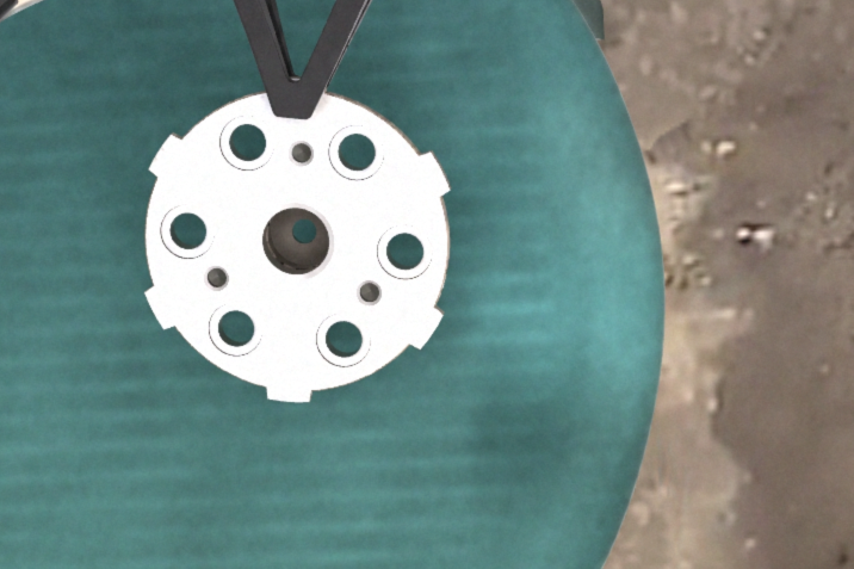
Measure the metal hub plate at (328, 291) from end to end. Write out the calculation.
Real size ≈ 12.1 cm
Opposite edges: (145, 242), (449, 247)
Apparent size = √((449 - 145)² + (247 - 242)²) = 304 px
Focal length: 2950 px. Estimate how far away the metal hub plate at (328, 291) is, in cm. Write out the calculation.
Distance = focal length × real size / apparent size = 2950 × 12.1 / 304 = 117.4 cm
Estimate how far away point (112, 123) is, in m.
1.267
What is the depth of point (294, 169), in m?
1.157
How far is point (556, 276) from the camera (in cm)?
122.2
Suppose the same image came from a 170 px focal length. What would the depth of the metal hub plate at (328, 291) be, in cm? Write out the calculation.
Distance = focal length × real size / apparent size = 170 × 12.1 / 304 = 6.8 cm
